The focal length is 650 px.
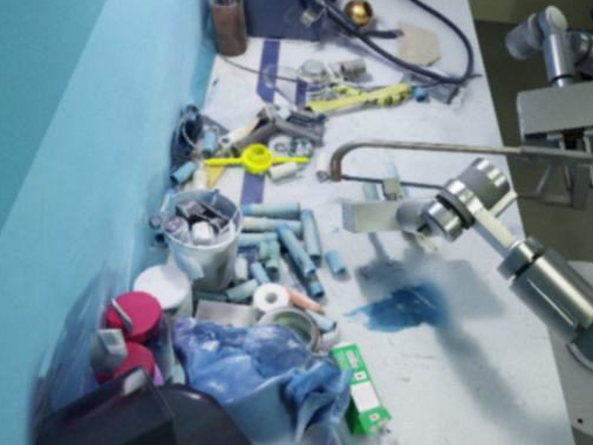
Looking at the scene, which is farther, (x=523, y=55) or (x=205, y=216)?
(x=523, y=55)

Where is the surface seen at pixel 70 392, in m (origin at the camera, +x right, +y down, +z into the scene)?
(-0.242, 0.183, 0.714)

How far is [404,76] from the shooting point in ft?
4.676

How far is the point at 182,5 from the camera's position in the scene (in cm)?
119.2

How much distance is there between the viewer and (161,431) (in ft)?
2.121

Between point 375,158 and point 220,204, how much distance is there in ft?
1.249

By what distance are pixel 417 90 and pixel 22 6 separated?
97.9 cm

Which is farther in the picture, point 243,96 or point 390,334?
point 243,96

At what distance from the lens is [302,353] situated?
2.824ft

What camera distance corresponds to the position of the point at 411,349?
98.0 cm

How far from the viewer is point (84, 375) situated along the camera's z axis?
0.762 metres

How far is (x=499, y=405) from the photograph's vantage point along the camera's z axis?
0.928m

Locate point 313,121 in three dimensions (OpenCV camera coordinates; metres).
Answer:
(0.034, -0.201, 1.300)

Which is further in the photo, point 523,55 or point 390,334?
point 523,55

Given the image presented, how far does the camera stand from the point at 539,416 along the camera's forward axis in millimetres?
921

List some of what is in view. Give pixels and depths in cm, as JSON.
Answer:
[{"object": "grey hacksaw", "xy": [544, 155], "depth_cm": 105.8}]

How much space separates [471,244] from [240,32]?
67.3 centimetres

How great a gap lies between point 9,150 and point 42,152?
68mm
